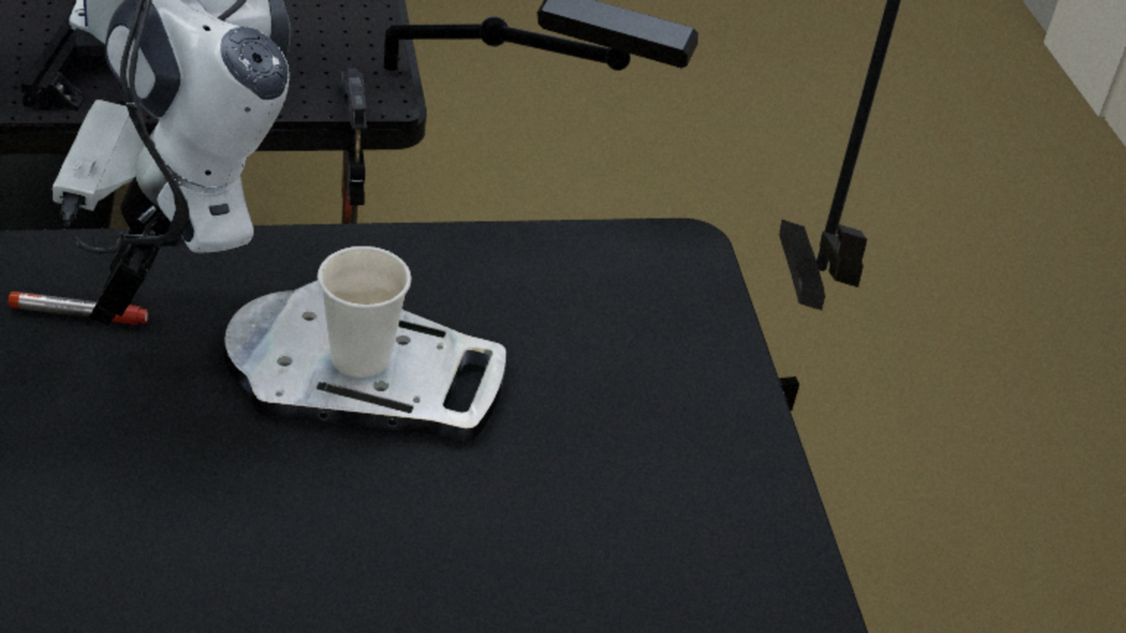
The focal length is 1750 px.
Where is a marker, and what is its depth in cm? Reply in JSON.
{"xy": [49, 301], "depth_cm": 177.0}
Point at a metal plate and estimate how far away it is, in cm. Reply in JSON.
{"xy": [280, 346], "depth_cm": 175.3}
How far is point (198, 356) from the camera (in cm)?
175.9
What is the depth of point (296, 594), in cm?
155.4
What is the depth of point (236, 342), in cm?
175.1
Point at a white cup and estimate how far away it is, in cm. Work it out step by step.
Location: (365, 302)
Endpoints: (364, 246), (364, 377)
Span in the image = 377 - 246 = 131 px
Actual span: about 13.0 cm
Depth = focal length * actual span / span in the image = 1750 * 13.0 / 131 = 173.7 cm
